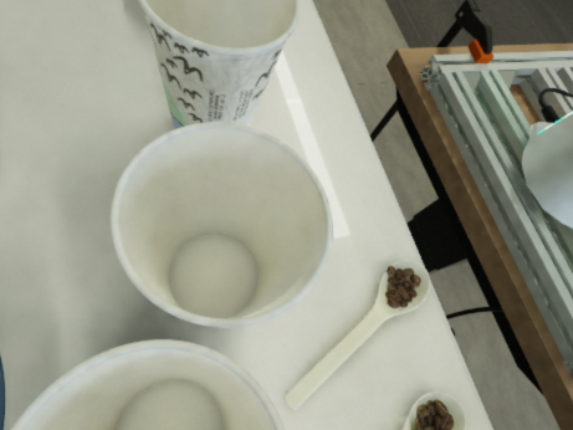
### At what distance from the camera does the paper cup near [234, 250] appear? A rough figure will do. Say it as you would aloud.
twenty-three centimetres

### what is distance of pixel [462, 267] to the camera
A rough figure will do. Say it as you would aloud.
one hundred thirty-six centimetres

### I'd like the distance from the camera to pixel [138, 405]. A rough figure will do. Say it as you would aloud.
eighteen centimetres

